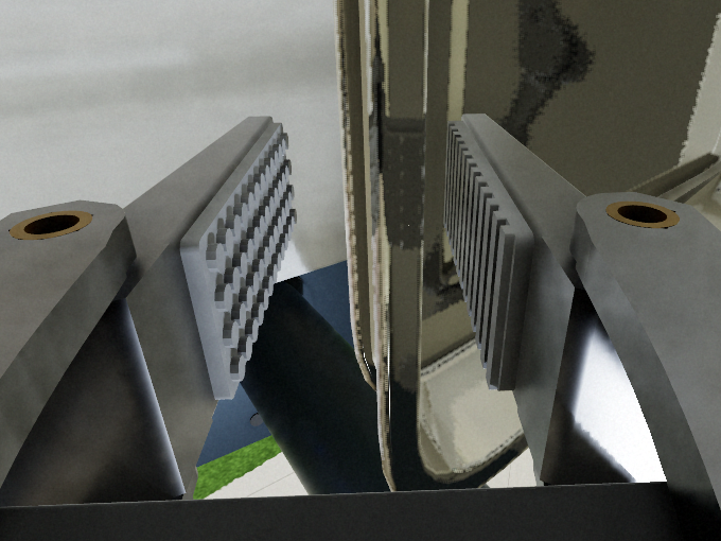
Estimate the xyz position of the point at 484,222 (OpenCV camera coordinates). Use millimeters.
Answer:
(16, -6, 67)

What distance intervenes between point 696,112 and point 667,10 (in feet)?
0.223

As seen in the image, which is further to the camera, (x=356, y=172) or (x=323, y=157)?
(x=323, y=157)

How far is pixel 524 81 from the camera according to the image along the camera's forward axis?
14.1cm

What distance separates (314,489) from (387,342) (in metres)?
0.516

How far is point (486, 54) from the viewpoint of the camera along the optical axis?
12.8cm

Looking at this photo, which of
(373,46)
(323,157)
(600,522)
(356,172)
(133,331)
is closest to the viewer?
(600,522)

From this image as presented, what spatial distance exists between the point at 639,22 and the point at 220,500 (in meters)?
0.197

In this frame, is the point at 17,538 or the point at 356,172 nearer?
the point at 17,538

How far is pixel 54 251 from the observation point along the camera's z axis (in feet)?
0.135

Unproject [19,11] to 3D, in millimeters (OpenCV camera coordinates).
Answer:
(-106, -81, 173)

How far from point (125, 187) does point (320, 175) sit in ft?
0.193

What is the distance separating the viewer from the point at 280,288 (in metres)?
0.824

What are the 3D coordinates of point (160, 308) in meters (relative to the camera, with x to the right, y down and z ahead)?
(-0.018, 0.004, 0.050)

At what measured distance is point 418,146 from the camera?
0.083 meters

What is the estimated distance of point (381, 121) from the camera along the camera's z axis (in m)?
0.077

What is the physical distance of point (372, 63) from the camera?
7.3 centimetres

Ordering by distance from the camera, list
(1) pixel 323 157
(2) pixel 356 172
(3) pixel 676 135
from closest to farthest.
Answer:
(2) pixel 356 172 → (1) pixel 323 157 → (3) pixel 676 135

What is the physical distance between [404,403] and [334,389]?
513mm

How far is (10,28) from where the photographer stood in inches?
6.57

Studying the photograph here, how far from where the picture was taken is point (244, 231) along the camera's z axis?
0.073 m

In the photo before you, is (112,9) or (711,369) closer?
(711,369)

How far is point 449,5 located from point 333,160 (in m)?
0.076
